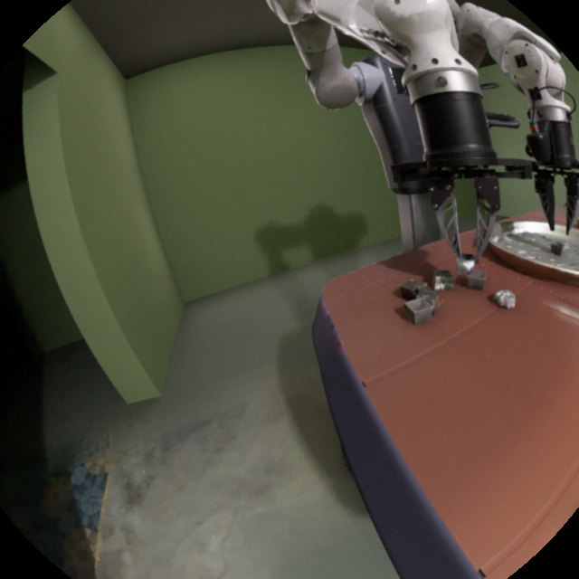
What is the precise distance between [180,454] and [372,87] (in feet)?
4.97

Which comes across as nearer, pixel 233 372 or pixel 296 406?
pixel 296 406

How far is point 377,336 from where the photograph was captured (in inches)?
8.34

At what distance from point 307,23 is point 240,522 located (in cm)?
136.8

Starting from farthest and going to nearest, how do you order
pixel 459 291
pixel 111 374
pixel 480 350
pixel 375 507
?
pixel 111 374
pixel 459 291
pixel 480 350
pixel 375 507

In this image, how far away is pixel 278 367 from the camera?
4.481 ft

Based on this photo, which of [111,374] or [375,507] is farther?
[111,374]

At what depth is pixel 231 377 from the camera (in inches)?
53.66

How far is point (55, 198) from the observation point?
0.79m

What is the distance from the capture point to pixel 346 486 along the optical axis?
66.0 cm

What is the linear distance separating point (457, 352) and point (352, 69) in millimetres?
687

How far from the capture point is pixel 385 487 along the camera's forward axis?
4.24 inches

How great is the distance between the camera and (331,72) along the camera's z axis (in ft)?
1.37

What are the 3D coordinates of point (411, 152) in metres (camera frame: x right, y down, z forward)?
(0.319, -0.360, 0.532)

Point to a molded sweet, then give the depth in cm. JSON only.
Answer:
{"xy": [418, 316], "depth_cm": 20.5}

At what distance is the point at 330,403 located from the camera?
0.21 meters

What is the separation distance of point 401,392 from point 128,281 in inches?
64.99

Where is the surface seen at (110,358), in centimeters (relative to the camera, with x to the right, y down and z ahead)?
(-102.3, 39.6, 113.6)

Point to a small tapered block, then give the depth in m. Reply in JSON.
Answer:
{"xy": [440, 283], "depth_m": 0.251}
